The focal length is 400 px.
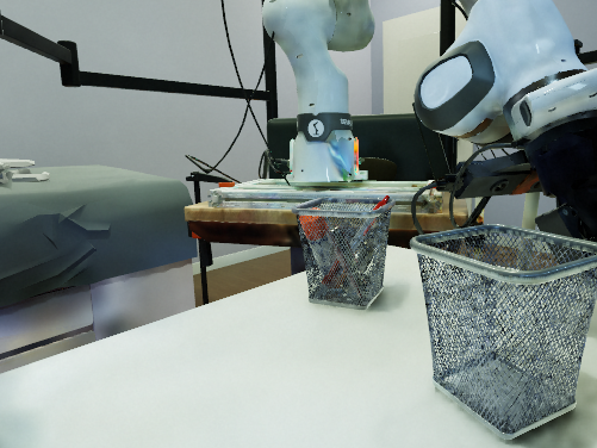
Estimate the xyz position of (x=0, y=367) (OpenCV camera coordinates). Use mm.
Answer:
(-933, 447, 1419)

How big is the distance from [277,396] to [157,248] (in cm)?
150.3

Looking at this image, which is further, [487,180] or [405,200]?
[405,200]

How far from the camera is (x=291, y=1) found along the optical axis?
0.730m

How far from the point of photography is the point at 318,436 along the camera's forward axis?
257 mm

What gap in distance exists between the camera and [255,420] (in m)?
0.277

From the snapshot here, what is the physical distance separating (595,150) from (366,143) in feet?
2.593

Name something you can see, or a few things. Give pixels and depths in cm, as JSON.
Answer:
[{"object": "grey mesh organiser", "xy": [331, 300], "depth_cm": 45.9}]

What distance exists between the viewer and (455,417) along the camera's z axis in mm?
261

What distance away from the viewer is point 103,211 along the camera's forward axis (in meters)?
1.548

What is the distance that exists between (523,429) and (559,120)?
0.268 meters

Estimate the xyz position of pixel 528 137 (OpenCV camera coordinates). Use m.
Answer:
(0.229, -0.086, 0.374)

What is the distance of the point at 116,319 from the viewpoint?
5.398ft

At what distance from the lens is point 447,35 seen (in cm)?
94.0

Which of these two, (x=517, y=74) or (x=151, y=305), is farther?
(x=151, y=305)

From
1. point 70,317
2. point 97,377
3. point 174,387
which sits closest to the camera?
point 174,387

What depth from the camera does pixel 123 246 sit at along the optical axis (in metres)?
1.606

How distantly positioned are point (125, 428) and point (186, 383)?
5.3 cm
